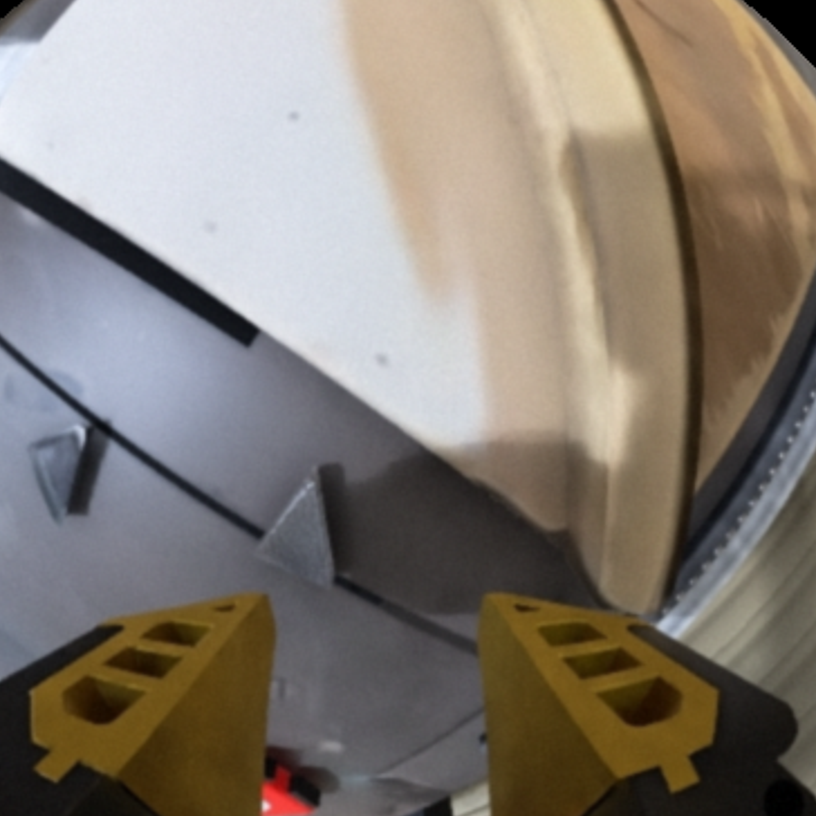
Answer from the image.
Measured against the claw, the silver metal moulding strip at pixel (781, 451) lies right.
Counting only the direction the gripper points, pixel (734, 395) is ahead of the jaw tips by 2.0 cm.
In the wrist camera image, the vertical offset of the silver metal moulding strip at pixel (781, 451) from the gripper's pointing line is 3.0 cm up.
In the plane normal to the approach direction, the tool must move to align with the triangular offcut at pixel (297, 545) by 2.2 cm left and 0.2 cm up.
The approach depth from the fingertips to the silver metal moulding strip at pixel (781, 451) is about 2.4 cm.
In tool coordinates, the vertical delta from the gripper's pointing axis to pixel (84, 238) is 9.3 cm up.
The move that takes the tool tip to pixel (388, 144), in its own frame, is 0.3 cm right, 10.1 cm up and 2.0 cm forward.
